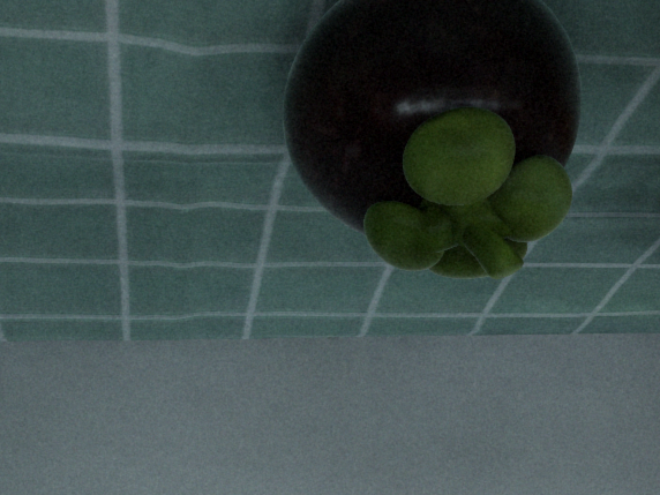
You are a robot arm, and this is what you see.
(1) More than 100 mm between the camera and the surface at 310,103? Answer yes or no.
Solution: Yes.
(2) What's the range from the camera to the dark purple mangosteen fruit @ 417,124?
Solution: Looks like 185 mm.
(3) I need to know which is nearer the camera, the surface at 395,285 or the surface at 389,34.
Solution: The surface at 389,34 is in front.
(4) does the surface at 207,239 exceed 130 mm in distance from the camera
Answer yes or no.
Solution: Yes.
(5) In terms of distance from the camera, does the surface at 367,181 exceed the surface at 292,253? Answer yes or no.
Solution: No.
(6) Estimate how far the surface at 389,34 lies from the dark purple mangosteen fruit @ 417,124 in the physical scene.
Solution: Estimated: 18 mm.
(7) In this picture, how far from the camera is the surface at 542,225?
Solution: 188 mm, roughly.
